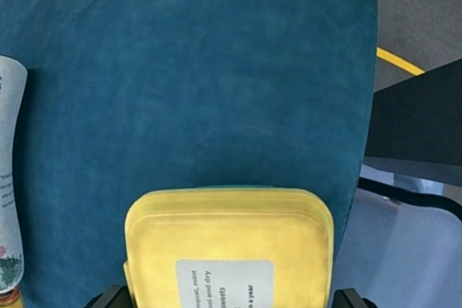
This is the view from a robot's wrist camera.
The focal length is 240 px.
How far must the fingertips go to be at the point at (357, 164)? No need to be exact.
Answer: around 11cm
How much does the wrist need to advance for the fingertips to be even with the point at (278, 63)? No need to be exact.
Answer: around 5cm
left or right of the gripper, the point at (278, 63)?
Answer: right
